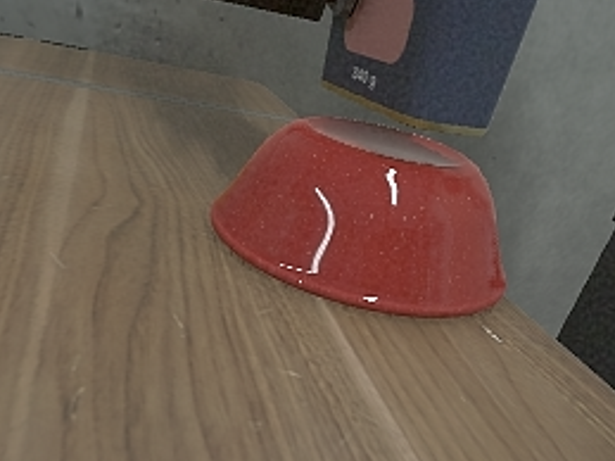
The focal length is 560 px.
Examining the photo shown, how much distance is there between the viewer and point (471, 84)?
24.2 cm

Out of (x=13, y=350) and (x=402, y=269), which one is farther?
(x=402, y=269)

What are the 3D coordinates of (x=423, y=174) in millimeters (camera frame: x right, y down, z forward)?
(50, -22, 251)

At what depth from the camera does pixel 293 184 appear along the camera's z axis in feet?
0.830

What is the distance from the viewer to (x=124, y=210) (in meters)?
0.279

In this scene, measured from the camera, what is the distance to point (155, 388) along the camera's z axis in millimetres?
158

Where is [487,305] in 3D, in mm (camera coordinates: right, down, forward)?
(83, 36, 261)

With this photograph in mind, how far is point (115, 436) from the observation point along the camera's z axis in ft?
0.449

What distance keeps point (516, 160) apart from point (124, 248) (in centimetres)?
85.7

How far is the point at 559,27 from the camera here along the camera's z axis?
2.967 ft

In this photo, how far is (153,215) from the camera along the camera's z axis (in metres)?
0.282

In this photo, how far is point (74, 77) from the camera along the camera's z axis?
554mm

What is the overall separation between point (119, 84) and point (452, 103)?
419 mm

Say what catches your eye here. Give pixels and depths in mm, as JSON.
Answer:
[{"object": "red bowl", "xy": [395, 217], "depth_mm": 241}]

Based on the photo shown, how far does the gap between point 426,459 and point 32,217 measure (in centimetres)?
19.5

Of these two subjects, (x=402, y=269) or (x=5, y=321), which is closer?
(x=5, y=321)

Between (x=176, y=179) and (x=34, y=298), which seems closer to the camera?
(x=34, y=298)

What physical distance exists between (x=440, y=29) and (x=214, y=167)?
7.58 inches
